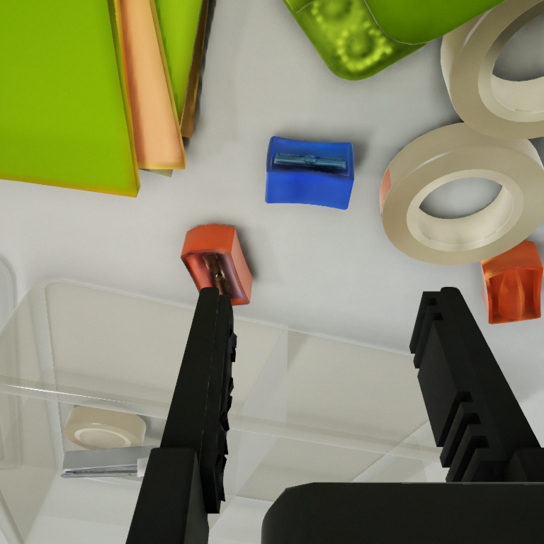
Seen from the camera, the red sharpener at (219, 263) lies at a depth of 7.5 in.
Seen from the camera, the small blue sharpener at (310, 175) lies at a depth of 5.8 in.
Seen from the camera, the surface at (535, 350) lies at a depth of 9.4 in.
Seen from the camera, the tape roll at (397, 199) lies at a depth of 6.2 in.
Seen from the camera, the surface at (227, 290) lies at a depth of 7.9 in.
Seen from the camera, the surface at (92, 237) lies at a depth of 7.9 in.
